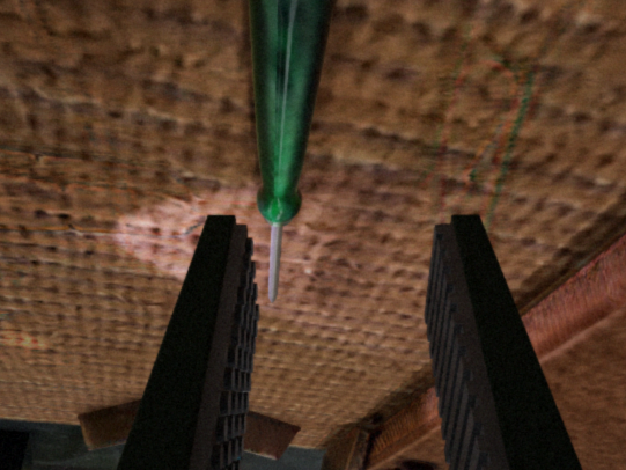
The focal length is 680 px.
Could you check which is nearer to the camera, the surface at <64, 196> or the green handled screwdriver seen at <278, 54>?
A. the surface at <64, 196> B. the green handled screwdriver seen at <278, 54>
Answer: B
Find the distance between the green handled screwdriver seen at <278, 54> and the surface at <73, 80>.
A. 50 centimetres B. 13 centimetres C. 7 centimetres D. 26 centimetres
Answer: C
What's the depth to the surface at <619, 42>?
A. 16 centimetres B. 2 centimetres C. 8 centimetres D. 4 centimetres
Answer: A
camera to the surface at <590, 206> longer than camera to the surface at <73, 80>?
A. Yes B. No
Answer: A
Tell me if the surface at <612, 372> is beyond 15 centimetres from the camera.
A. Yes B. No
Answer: A
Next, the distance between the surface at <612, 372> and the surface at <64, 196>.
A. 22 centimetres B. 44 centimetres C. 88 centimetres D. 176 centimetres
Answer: A
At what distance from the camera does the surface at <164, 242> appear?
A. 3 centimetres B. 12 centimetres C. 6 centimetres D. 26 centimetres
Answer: D
